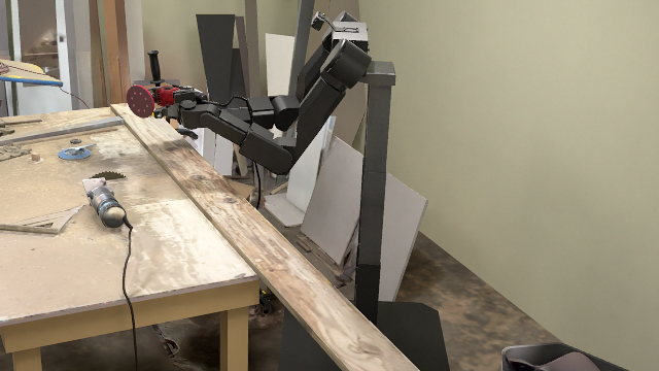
What's the depth to the long grey metal bar at [14, 138]?
[A] 609cm
[B] 175cm
[C] 327cm
-> C
what is distance of the long wooden board at [197, 180] to the camera
[A] 76cm
[B] 299cm
[C] 150cm
[D] 594cm
-> B
depth check: the grey speed square at [59, 224] beyond point [340, 270]?
[A] Yes
[B] No
-> B
Camera distance of point [305, 143]?
[A] 63cm
[B] 175cm
[C] 292cm
[D] 105cm
-> C
Distance of point [518, 257] from the lens?
[A] 420cm
[B] 247cm
-> A
In three-dimensional space, how far apart are the long grey metal bar at [14, 138] and the long wooden board at [197, 180]?
[A] 45cm
[B] 75cm
[C] 27cm
[D] 123cm
-> B
